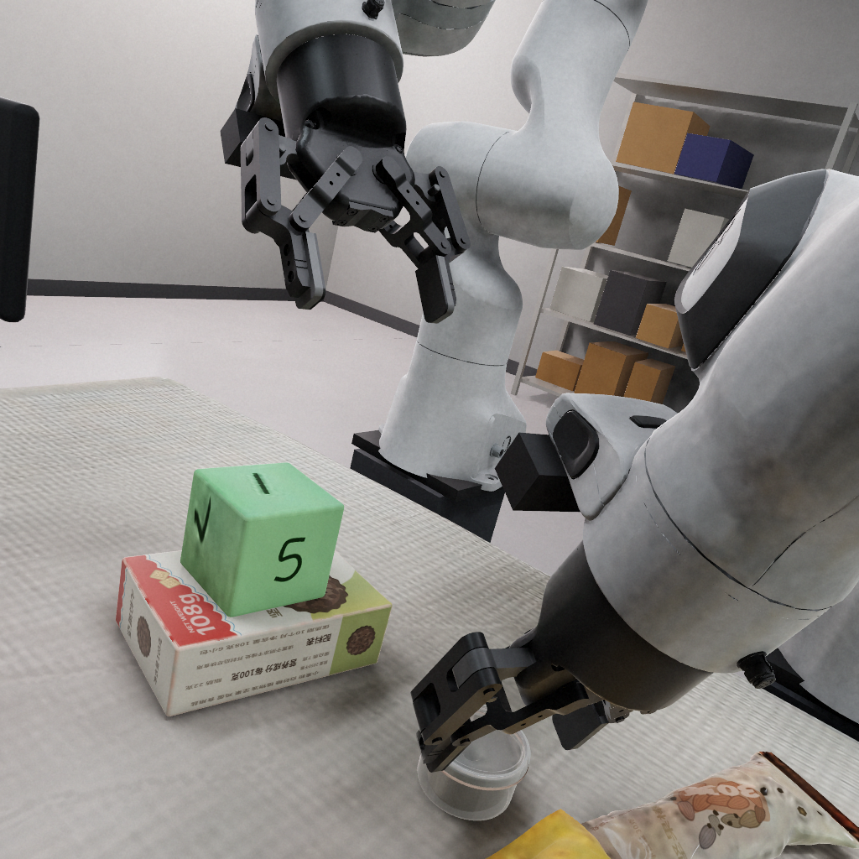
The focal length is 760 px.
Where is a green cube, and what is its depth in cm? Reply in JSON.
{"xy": [291, 543], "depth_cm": 46.2}
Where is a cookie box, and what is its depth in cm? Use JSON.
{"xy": [186, 676], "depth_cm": 42.8}
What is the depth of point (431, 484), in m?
0.862
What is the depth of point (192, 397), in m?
0.954
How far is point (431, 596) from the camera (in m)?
0.635
